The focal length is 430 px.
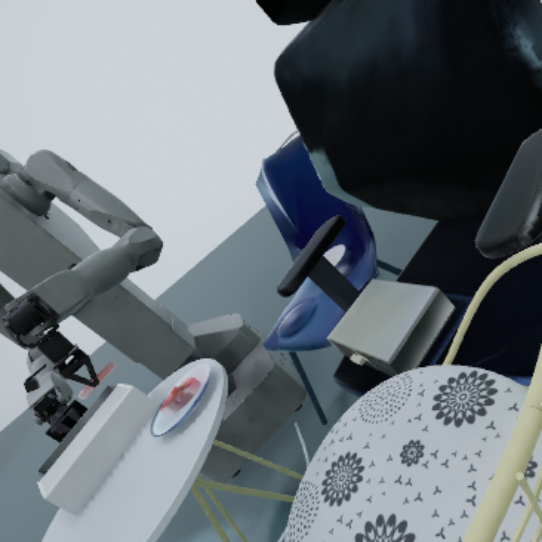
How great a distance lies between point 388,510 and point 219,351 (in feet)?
4.389

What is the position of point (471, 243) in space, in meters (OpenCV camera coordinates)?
(0.450, -0.061, 0.938)

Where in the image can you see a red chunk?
(184, 396)

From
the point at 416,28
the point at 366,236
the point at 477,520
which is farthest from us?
the point at 366,236

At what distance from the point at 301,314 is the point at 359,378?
50.8 cm

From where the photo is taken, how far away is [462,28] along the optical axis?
71.9cm

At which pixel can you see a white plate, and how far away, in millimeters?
(160, 427), 837 millimeters

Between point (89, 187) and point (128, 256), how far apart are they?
0.320 meters

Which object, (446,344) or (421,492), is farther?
(446,344)

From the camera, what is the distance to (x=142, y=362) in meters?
1.608

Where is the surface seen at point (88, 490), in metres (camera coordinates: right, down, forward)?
(-0.356, 0.431, 0.879)

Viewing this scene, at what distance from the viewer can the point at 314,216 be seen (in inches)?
58.36

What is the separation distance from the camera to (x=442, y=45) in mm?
745

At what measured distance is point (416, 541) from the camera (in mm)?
490

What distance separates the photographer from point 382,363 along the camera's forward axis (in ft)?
2.601

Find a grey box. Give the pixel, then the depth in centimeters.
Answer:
[372, 338], 85.1 centimeters

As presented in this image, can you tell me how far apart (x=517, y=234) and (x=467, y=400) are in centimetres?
24.0

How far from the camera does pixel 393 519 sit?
533 millimetres

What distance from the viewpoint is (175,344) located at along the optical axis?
63.70 inches

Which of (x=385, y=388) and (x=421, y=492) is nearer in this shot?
(x=421, y=492)
